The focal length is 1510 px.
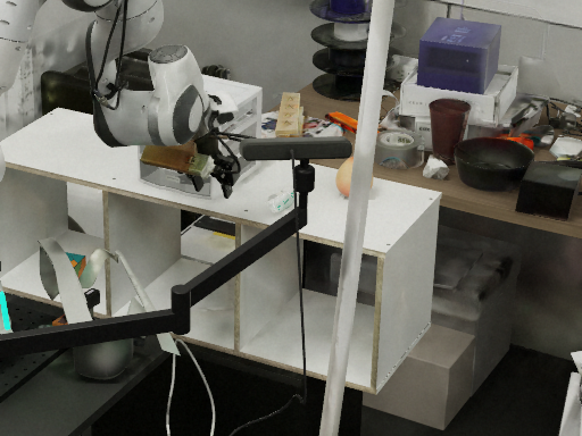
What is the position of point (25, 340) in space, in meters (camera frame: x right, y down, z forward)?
(-0.370, 0.170, 2.100)

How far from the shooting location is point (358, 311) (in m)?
3.183

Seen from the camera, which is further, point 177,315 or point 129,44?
point 129,44

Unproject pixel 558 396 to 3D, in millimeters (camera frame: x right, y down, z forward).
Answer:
(677, 453, 3816)

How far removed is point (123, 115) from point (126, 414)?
0.858 meters

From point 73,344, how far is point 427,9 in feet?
6.239

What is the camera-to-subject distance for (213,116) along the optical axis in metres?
2.688

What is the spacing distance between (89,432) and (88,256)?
48.7 cm

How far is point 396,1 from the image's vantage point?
380.7 cm

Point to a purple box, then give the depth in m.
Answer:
[464,66], 3.307 m

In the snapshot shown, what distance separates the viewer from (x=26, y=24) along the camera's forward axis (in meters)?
2.278

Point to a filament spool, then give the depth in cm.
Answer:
(326, 34), 367.0 cm

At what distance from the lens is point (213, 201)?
2.957 metres

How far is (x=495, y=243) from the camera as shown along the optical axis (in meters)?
3.871

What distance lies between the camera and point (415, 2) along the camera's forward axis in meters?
3.783

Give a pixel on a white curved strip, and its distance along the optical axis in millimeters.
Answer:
(60, 267), 2492 millimeters

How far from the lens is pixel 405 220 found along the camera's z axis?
9.523 ft

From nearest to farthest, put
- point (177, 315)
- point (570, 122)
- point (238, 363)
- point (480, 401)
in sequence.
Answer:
1. point (177, 315)
2. point (238, 363)
3. point (570, 122)
4. point (480, 401)

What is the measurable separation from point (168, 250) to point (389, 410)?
0.762 meters

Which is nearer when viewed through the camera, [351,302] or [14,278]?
[351,302]

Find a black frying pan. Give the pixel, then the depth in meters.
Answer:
(495, 167), 3.314 meters
